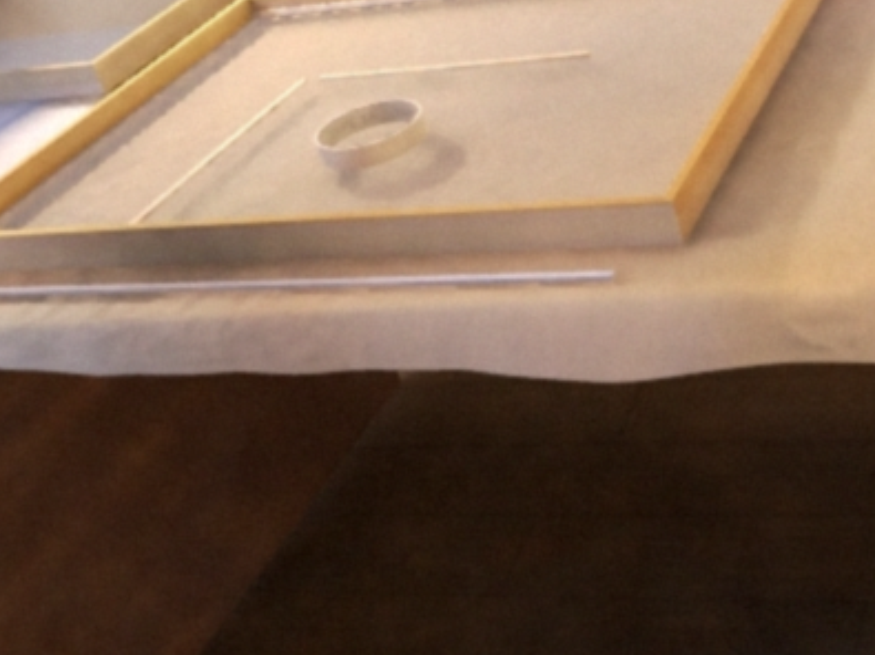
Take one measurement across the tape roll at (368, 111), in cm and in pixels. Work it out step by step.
Real size ≈ 7.9 cm
Edges: (319, 152), (424, 117)
Apparent size = sqrt((424 - 319)^2 + (152 - 117)^2) = 111 px
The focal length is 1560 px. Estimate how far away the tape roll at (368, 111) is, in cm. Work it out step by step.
Depth = focal length * real size / apparent size = 1560 * 7.9 / 111 = 111.0 cm
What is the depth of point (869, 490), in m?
2.027
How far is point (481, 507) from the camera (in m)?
2.184
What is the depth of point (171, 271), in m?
1.061
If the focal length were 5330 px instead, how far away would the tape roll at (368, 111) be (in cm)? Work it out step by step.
Depth = focal length * real size / apparent size = 5330 * 7.9 / 111 = 379.3 cm
